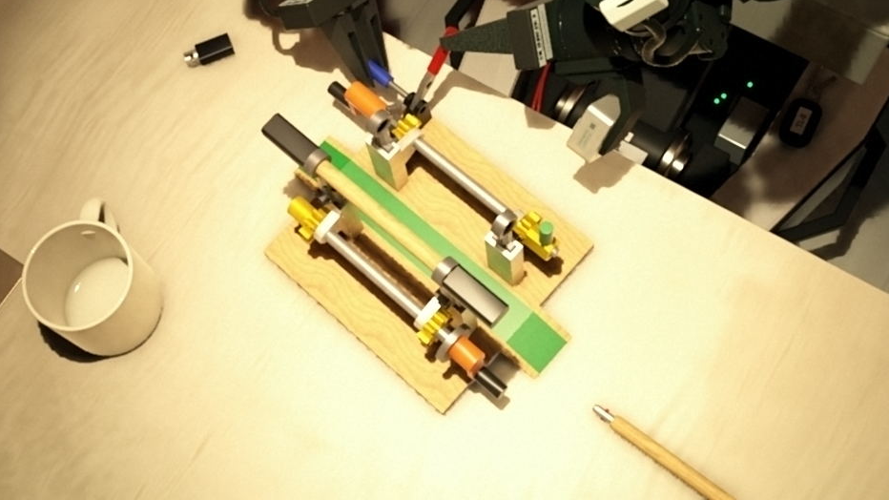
camera-to-pinion @ (530, 237) distance:
36.1 in
required jaw opening for the white mug:
3.5 in
true distance the white mug @ (81, 290) to the pinion @ (530, 237):
15.1 in
measured depth of the white mug:
40.5 in
